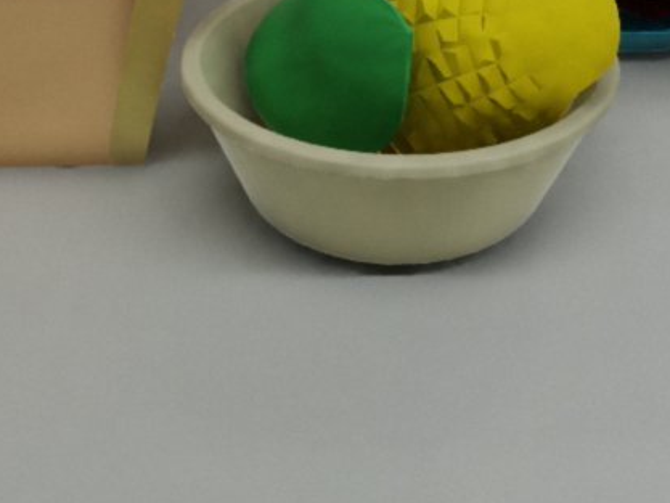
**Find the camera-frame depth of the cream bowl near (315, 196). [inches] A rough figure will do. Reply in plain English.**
About 9 inches from the camera.

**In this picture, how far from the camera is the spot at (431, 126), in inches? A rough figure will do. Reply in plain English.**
About 9 inches from the camera.

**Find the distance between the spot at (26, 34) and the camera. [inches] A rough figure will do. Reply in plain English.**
It's roughly 10 inches from the lens.

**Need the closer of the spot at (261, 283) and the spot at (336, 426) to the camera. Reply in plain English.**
The spot at (336, 426) is closer to the camera.

